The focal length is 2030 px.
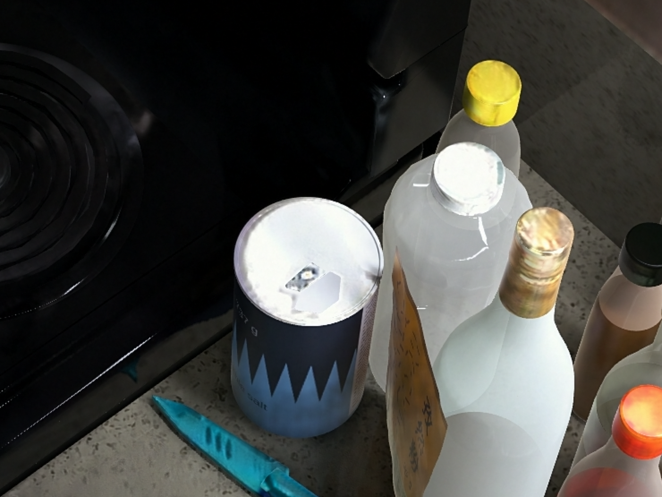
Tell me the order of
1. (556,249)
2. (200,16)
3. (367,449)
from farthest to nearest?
(200,16) > (367,449) > (556,249)

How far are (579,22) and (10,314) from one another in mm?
390

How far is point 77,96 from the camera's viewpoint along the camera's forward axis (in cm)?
132.5

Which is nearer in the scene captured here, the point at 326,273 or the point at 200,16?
the point at 326,273

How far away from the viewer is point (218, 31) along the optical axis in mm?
1337

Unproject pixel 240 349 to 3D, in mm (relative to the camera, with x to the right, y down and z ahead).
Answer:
(-54, 60, 1209)

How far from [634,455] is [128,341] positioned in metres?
0.35

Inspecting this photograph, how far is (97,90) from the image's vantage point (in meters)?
1.33

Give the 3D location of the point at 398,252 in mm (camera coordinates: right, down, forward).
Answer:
(38, 2, 1133)

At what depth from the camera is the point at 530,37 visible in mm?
1292

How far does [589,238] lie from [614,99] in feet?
0.41

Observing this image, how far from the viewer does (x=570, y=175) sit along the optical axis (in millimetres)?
1345

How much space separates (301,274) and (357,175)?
14.3 centimetres

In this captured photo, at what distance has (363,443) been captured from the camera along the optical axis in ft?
4.12

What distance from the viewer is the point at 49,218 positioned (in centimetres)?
126.5

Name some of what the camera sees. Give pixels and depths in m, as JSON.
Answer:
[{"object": "dark blue canister", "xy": [301, 284], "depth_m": 1.153}]

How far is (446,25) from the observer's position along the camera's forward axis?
121.4 centimetres

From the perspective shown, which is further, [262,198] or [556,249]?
[262,198]
